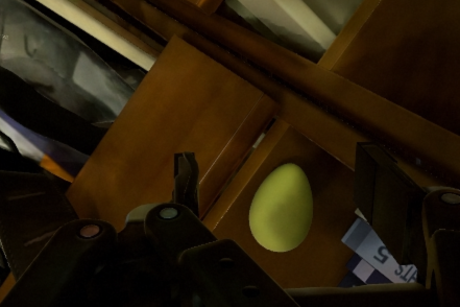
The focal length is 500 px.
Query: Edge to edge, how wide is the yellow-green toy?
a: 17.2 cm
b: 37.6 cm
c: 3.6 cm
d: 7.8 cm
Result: c: 3.6 cm
